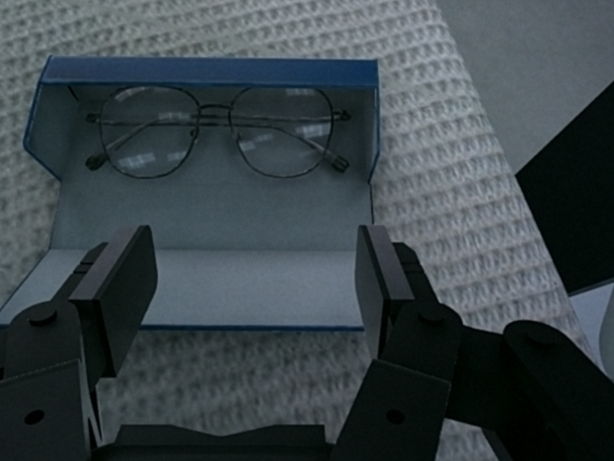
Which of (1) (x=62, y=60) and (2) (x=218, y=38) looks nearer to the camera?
(1) (x=62, y=60)

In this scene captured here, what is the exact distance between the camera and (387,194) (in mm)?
237

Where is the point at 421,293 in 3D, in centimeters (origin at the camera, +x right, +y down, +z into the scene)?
(2.6, 1.4, 10.8)

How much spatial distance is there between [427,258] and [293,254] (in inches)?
2.54

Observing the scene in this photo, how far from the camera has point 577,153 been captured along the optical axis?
1.441 ft

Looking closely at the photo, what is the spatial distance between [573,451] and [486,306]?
0.508ft

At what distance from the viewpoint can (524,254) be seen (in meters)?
0.230

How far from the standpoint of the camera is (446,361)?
8.2 cm

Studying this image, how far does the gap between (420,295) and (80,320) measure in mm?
74

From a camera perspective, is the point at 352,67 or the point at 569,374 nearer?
the point at 569,374

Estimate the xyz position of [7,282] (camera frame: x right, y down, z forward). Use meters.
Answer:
(-0.139, 0.024, 0.215)

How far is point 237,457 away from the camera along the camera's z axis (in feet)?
0.218

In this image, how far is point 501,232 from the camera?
233 millimetres

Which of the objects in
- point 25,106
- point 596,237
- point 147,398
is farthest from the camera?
point 596,237

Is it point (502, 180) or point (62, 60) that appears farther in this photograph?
point (502, 180)

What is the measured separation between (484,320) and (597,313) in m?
0.884

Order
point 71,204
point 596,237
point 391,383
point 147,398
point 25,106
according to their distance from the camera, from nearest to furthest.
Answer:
point 391,383 → point 147,398 → point 71,204 → point 25,106 → point 596,237

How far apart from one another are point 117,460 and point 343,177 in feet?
0.604

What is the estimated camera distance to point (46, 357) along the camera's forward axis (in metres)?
0.081

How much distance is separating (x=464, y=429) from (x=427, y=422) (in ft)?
0.518

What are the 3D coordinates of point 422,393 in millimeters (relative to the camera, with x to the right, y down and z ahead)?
(17, 24, 70)

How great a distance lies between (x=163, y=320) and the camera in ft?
0.584

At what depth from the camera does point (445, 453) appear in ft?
0.657
